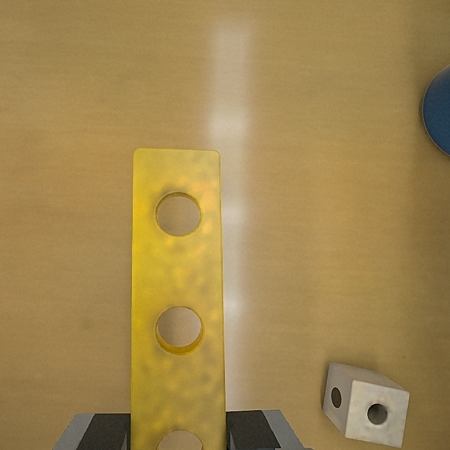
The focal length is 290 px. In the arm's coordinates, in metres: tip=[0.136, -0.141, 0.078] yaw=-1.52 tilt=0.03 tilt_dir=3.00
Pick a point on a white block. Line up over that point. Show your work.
White block: at (358, 396)
Going straight down, the gripper lands at: (180, 326)
Error right in the image ≈ 0.094 m
Error up in the image ≈ -0.030 m
Image right, in the arm's axes = (cos(yaw), sin(yaw)) = (cos(-1.52), sin(-1.52)) = (0.051, -0.999)
Image up, in the arm's axes = (-sin(yaw), cos(yaw)) = (0.999, 0.051)
Move = error right · image right + error up · image up = 0.094 · (0.051, -0.999) + (-0.030) · (0.999, 0.051) = (-0.025, -0.095) m
New position = tip + move = (0.136, -0.141) + (-0.025, -0.095) = (0.111, -0.236) m
Distance to move = √((-0.025)² + (-0.095)²) = 0.098 m
Lined up already (within 0.02 m)? 0.098 ≥ 0.02, so no
